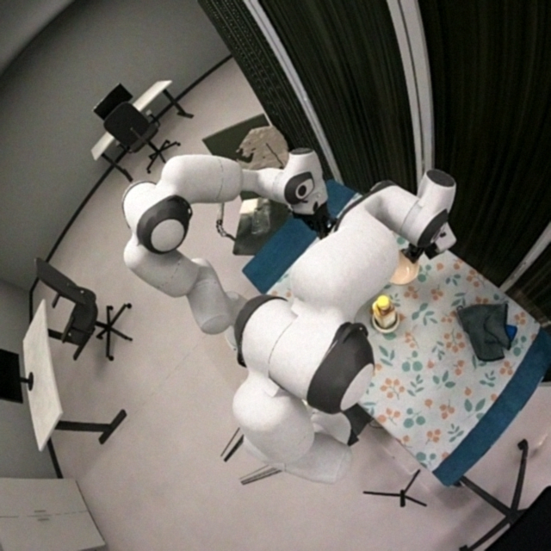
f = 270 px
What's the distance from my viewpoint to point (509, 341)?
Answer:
64.1 cm.
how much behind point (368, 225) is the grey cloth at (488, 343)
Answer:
29.4 cm.
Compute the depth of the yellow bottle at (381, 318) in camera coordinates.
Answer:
74.4 cm.
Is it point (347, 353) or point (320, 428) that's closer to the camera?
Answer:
Point (347, 353).
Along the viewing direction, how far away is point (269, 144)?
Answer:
140.8 cm.
